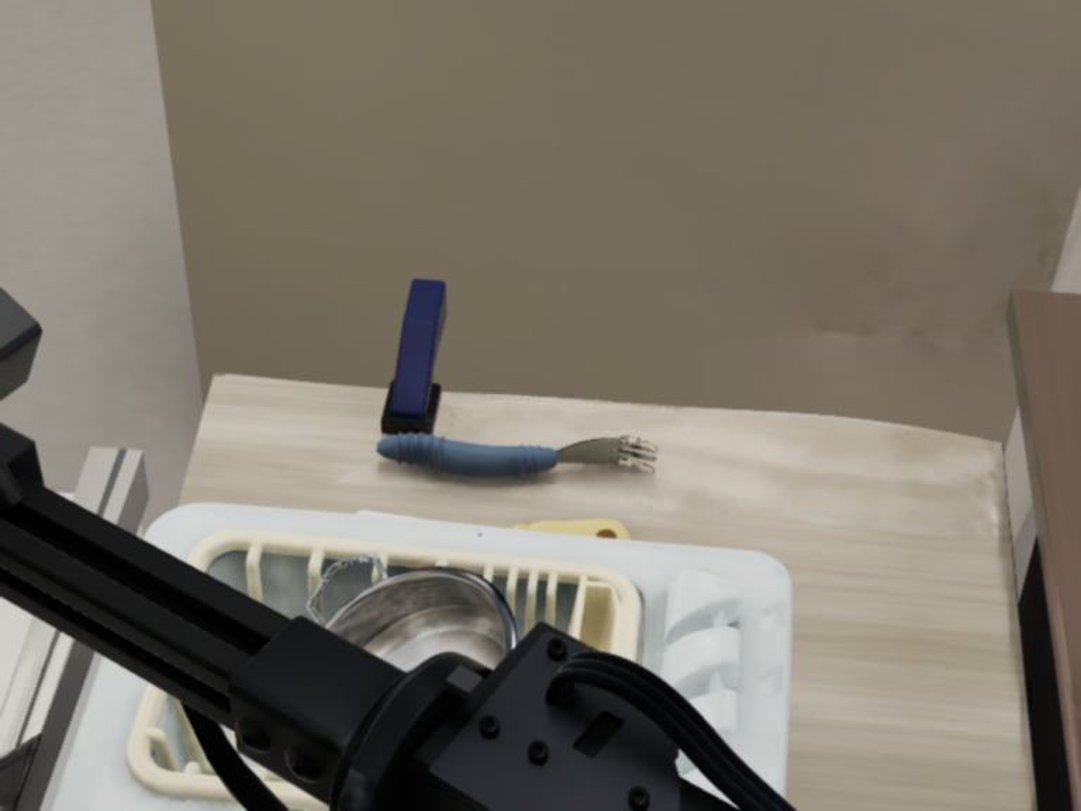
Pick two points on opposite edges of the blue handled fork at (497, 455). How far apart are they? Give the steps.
Actual size ≈ 13.4 cm
Edge pixels: (380, 454), (655, 458)
Size in pixels = √((655 − 380)² + (458 − 454)²) = 275 px
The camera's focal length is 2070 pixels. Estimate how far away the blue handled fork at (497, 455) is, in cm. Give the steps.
Distance = focal length × actual size / size in pixels = 2070 × 13.4 / 275 = 100.9 cm
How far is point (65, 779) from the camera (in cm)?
77.1
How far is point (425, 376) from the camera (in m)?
1.029
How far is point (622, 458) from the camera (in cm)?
101.2
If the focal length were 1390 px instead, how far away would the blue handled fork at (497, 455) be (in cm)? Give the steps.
Distance = focal length × actual size / size in pixels = 1390 × 13.4 / 275 = 67.7 cm
